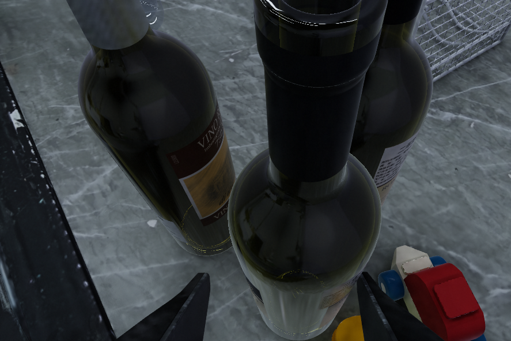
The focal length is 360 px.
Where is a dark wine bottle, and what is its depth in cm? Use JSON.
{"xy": [322, 247], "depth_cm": 14.5}
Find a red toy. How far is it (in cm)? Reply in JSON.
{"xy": [434, 306], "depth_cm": 27.8}
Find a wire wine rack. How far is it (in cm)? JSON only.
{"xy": [508, 22], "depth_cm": 46.7}
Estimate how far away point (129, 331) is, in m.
0.151
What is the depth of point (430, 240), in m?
0.372
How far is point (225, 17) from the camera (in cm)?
51.3
